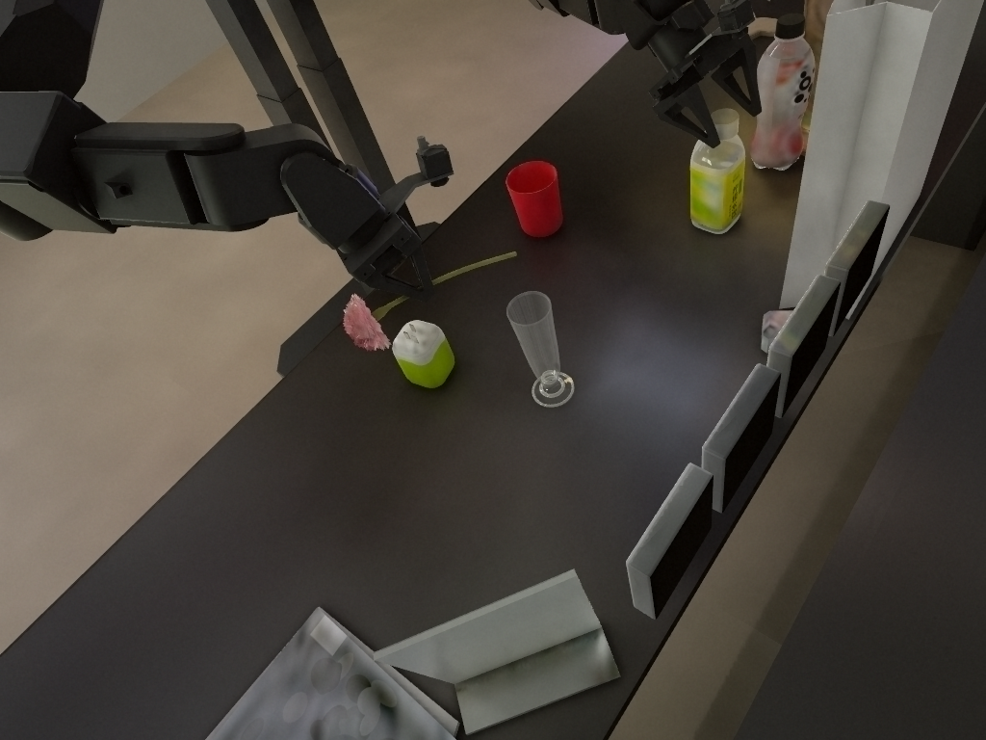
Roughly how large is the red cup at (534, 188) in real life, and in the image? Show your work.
Real span ≈ 10.8 cm
Endpoints: (526, 163), (550, 235)
Span in the image = √((550 - 526)² + (235 - 163)²) = 76 px
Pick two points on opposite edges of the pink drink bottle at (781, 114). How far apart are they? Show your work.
Real span ≈ 17.4 cm
Endpoints: (777, 169), (788, 39)
Span in the image = √((788 - 777)² + (169 - 39)²) = 130 px
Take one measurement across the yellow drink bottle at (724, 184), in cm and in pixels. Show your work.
Real span ≈ 6.7 cm
Endpoints: (690, 184), (743, 184)
Span in the image = 743 - 690 = 53 px
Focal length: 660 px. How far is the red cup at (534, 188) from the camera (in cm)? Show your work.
Depth = focal length · real span / span in the image = 660 · 10.8 / 76 = 93.8 cm
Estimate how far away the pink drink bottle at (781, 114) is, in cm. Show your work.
Depth = focal length · real span / span in the image = 660 · 17.4 / 130 = 88.3 cm
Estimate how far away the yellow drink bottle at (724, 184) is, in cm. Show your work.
Depth = focal length · real span / span in the image = 660 · 6.7 / 53 = 83.4 cm
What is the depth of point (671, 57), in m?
0.77
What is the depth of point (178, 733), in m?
0.67
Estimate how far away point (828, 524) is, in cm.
136.7
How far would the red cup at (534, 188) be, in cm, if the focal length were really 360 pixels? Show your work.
Depth = focal length · real span / span in the image = 360 · 10.8 / 76 = 51.2 cm
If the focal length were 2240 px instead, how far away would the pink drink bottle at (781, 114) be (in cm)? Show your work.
Depth = focal length · real span / span in the image = 2240 · 17.4 / 130 = 299.8 cm
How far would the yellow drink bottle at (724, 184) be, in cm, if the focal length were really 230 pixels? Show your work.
Depth = focal length · real span / span in the image = 230 · 6.7 / 53 = 29.1 cm
